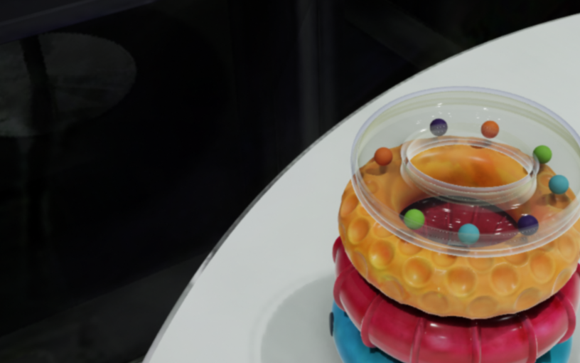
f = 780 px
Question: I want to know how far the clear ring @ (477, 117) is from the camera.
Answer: Its depth is about 286 millimetres.

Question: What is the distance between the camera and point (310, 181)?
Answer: Point (310, 181) sits about 418 millimetres away.

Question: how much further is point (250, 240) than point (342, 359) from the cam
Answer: It's 77 millimetres deeper.

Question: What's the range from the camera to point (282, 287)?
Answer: 357 millimetres, roughly.

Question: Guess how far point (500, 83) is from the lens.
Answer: Maybe 489 millimetres.

